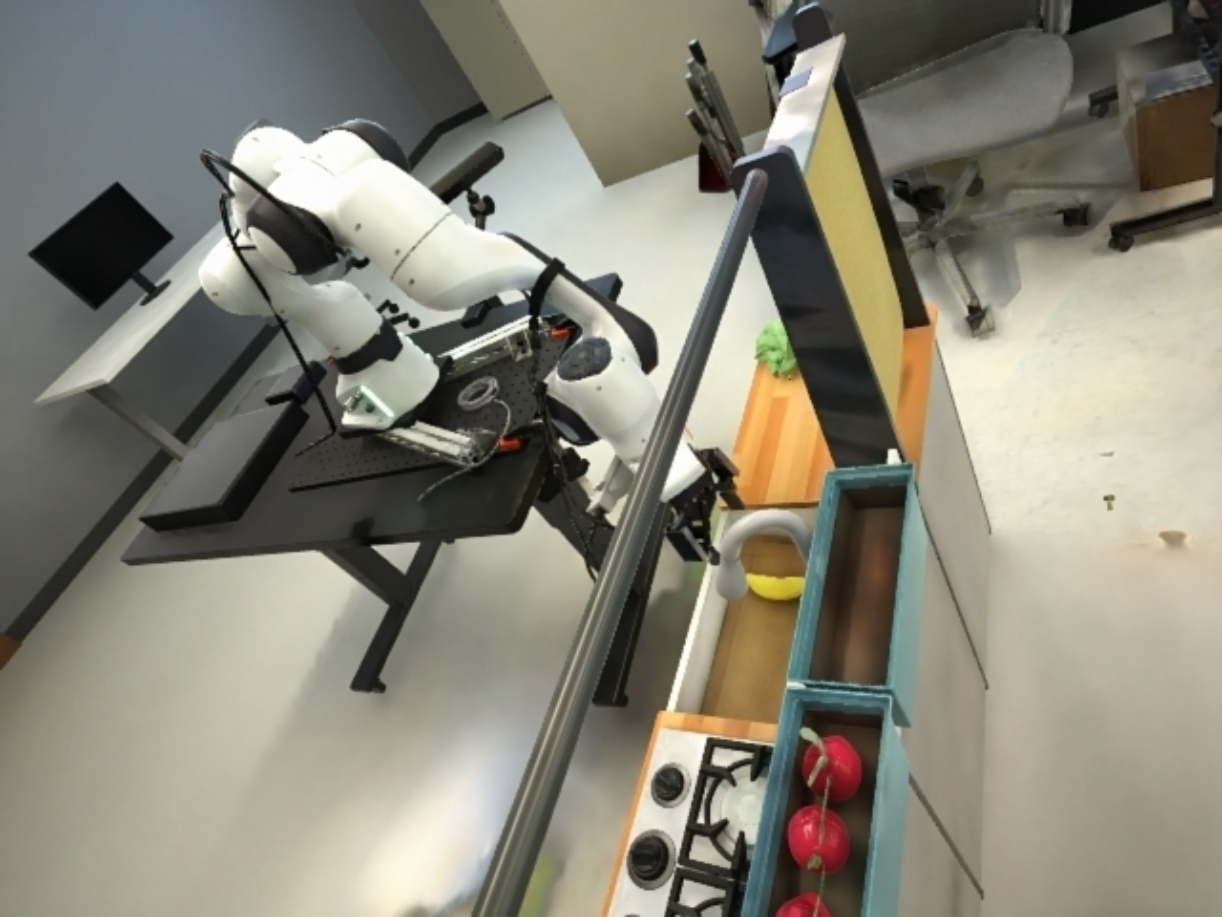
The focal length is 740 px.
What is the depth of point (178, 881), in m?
1.992
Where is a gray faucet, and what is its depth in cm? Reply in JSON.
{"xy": [734, 574], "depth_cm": 82.5}
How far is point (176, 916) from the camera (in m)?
1.913
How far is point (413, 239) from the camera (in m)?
0.818
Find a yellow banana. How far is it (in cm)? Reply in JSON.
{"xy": [768, 589], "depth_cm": 106.4}
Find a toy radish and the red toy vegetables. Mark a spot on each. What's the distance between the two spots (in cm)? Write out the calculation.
Toy radish: pixel (823, 860), depth ≈ 59.5 cm
Red toy vegetables: pixel (839, 765), depth ≈ 63.2 cm
Difference in the image plane ≈ 6.6 cm
Depth difference = 63.2 − 59.5 = 3.7 cm
Total distance = √(difference in the image plane² + depth difference²) = √(6.6² + 3.7²) = 7.6 cm
